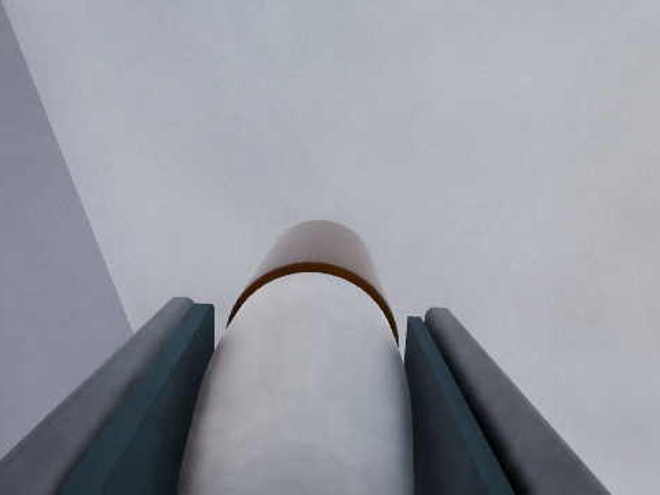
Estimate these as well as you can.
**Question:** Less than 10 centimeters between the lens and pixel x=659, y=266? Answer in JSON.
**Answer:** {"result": false}

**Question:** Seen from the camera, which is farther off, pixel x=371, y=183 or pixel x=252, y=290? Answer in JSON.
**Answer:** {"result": "pixel x=371, y=183"}

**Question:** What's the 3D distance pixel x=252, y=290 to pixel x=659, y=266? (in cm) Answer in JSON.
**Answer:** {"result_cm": 20.0}

